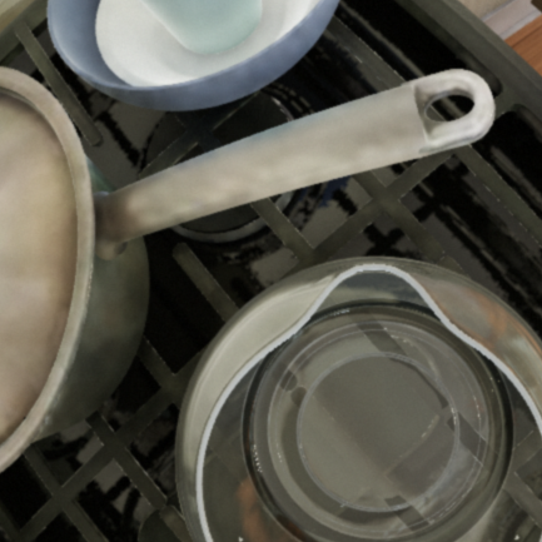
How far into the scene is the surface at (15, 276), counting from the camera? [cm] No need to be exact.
Somewhere near 21 centimeters.
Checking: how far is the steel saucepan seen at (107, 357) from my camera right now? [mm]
It's about 253 millimeters away.
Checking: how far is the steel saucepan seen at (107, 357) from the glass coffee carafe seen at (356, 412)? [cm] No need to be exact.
Just about 13 centimeters.
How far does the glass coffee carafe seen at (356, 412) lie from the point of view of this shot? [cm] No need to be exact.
Looks like 27 centimeters.
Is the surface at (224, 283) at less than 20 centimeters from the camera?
nope
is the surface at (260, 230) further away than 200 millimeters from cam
yep
